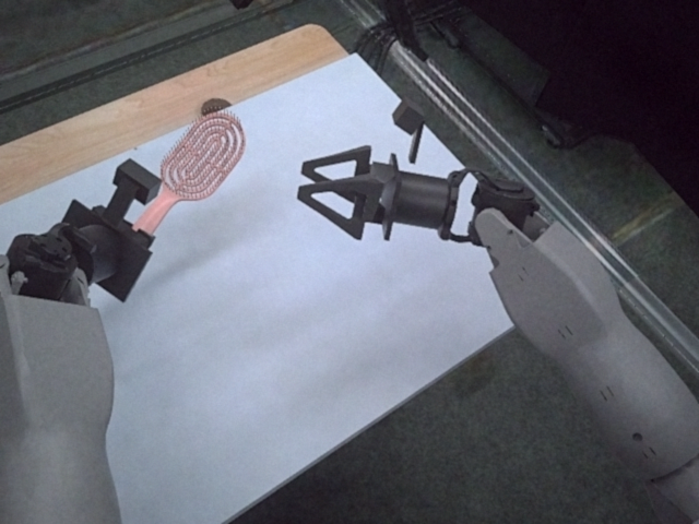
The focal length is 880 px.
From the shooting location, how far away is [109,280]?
0.930 meters

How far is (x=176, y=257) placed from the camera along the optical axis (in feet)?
3.661

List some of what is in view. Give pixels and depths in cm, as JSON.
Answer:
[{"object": "pink hairbrush", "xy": [145, 222], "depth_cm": 101.3}]

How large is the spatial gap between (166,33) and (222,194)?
3.812 ft

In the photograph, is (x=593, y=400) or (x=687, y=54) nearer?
(x=593, y=400)

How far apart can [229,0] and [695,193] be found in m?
1.252

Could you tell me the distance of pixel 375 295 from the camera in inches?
44.73

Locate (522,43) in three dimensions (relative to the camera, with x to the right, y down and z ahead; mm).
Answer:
(459, -580, 2327)

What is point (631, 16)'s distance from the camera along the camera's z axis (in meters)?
1.862

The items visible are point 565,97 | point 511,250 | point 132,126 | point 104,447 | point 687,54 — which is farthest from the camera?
point 565,97

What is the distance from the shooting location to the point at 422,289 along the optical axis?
115.3 centimetres

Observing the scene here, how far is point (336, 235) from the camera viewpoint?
117.7 centimetres

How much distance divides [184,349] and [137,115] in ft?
1.282

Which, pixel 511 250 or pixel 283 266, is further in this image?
pixel 283 266

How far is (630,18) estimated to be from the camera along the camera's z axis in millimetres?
1865

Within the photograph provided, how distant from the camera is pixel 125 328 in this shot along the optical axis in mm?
1051

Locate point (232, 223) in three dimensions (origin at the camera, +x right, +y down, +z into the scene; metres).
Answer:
(-0.155, -0.051, 1.159)

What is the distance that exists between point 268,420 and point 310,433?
0.170 ft
